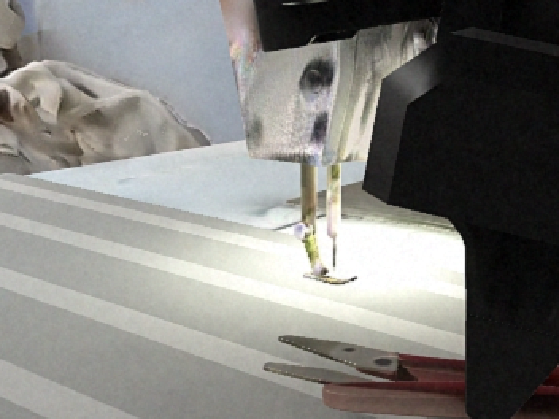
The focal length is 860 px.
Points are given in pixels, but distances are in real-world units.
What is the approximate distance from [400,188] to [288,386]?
171 millimetres

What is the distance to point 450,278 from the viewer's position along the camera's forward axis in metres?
0.404

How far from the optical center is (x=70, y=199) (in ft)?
1.895

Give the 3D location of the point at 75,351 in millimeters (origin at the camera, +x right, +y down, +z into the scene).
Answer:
(-74, 53, 329)

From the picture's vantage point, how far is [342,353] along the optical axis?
0.850 feet

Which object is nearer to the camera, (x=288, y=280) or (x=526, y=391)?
(x=526, y=391)

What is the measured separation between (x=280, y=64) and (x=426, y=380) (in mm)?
174

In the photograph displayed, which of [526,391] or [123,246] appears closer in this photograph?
[526,391]

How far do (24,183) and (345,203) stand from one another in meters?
0.226

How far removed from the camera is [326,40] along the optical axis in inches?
9.78

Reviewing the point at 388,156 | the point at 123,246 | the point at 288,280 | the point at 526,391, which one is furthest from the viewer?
the point at 123,246

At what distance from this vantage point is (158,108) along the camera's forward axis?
4.808 ft

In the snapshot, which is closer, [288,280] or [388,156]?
[388,156]

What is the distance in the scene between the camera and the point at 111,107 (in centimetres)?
152.7

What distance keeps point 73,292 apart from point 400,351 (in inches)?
6.12

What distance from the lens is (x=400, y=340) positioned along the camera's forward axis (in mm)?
330

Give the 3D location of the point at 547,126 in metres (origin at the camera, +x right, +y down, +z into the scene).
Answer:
(0.040, -0.013, 0.125)

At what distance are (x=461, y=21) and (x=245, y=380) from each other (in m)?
0.158

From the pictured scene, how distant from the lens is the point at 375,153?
5.46 inches

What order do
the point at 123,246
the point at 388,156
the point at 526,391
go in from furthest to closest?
the point at 123,246 > the point at 526,391 > the point at 388,156

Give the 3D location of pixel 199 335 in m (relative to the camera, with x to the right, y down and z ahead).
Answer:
(-0.031, 0.049, 0.341)

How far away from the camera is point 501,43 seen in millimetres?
131

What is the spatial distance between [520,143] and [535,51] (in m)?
0.014
